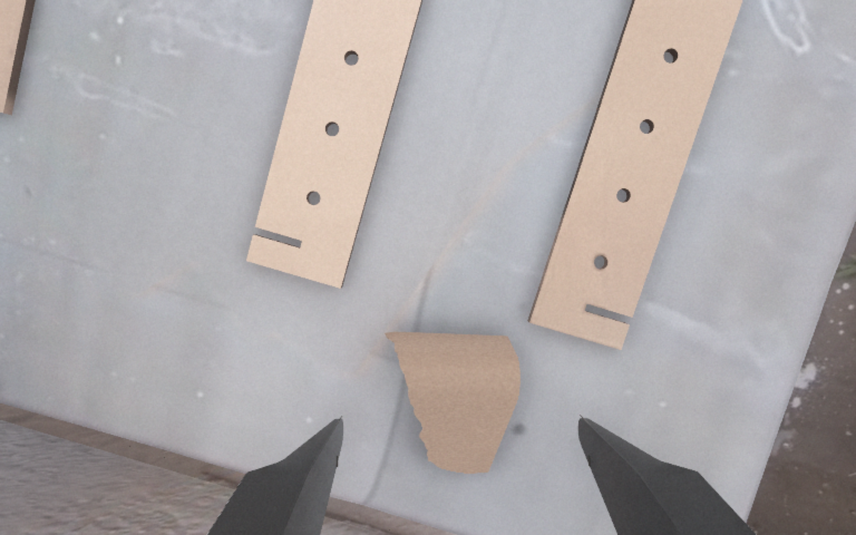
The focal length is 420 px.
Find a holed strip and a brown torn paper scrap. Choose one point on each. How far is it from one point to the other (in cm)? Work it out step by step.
Holed strip: pixel (636, 169), depth ≈ 14.5 cm
Brown torn paper scrap: pixel (457, 438), depth ≈ 14.2 cm
Gap in the image plane ≈ 11.0 cm
Depth gap = 14.5 − 14.2 = 0.3 cm
Distance = √(gap in the image plane² + depth gap²) = √(11.0² + 0.3²) = 11.0 cm
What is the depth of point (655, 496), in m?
0.08
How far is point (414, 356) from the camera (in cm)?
13.3
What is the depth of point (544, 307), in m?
0.15
